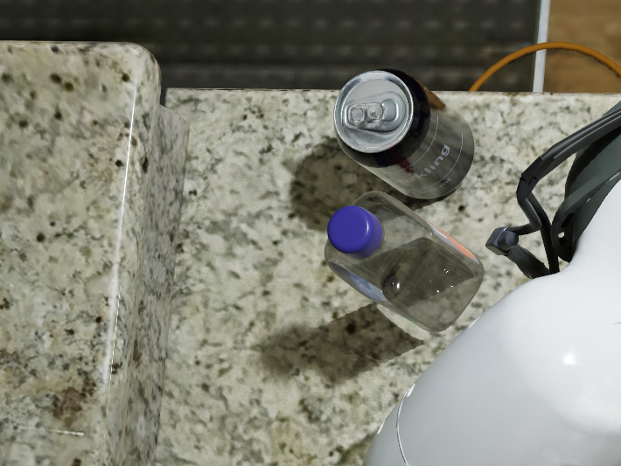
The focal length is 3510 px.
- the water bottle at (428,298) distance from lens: 7.4 feet
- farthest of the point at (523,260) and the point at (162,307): The point at (162,307)
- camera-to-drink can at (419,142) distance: 7.4 feet
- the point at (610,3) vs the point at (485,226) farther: The point at (610,3)
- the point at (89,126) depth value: 7.6 feet
